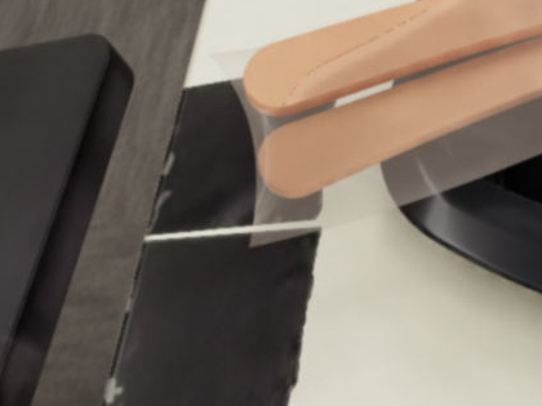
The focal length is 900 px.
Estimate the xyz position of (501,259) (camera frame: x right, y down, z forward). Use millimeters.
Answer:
(40, 10, 160)

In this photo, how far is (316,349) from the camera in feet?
0.655

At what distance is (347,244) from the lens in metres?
0.211

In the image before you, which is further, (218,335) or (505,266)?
(218,335)

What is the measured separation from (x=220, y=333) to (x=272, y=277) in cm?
1.8

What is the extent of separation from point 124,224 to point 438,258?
1175 mm

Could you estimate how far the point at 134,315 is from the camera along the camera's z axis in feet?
0.742

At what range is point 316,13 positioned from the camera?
0.843 ft

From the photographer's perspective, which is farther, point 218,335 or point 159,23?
point 159,23

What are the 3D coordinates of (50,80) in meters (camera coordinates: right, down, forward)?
(-0.092, -0.051, 0.372)

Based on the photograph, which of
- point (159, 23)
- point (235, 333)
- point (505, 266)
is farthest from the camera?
point (159, 23)

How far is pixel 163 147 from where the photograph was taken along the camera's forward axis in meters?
1.399

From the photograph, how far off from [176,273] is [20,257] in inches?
4.60

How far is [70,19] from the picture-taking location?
1694 mm

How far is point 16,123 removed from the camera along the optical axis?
36.7 cm

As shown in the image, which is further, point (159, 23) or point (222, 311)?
point (159, 23)

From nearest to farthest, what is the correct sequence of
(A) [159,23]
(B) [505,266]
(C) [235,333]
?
(B) [505,266], (C) [235,333], (A) [159,23]

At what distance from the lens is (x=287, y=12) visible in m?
0.263

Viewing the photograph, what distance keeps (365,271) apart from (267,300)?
24 millimetres

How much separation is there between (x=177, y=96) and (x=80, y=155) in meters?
1.119

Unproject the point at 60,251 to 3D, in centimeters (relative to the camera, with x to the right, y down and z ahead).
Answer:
(-7.8, 1.8, 32.9)

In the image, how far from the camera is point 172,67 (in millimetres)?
1492
